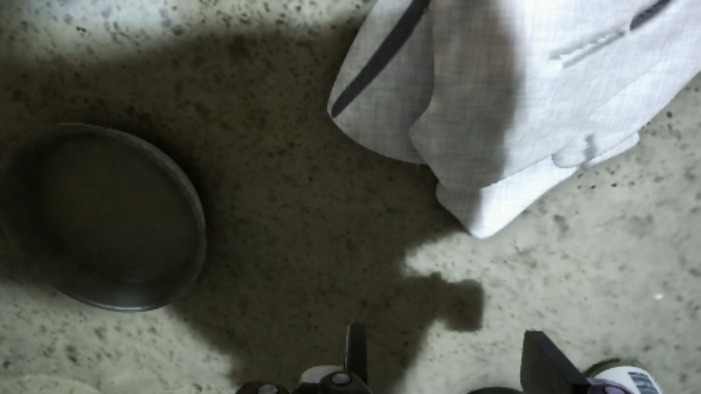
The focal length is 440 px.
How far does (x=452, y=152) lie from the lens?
8.30 inches

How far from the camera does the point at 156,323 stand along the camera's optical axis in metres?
0.347

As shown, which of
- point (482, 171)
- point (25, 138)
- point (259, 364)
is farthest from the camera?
point (259, 364)

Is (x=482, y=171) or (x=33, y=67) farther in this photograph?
(x=33, y=67)

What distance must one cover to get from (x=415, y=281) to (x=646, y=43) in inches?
7.49

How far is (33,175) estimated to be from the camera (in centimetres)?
28.9

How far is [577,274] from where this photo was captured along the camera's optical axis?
0.973 feet

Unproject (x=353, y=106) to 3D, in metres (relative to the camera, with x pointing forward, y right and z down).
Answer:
(0.222, 0.002, -0.046)

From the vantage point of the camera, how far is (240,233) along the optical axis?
0.305m

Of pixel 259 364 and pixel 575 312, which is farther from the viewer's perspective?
pixel 259 364

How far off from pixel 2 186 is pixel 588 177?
0.357 meters

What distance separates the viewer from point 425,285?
1.019 feet

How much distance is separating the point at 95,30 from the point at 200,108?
2.80 inches

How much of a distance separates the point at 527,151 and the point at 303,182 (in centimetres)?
13.5

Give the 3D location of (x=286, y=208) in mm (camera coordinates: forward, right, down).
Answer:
(294, -42, 8)

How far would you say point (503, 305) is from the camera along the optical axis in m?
0.312

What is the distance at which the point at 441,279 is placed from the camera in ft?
1.008
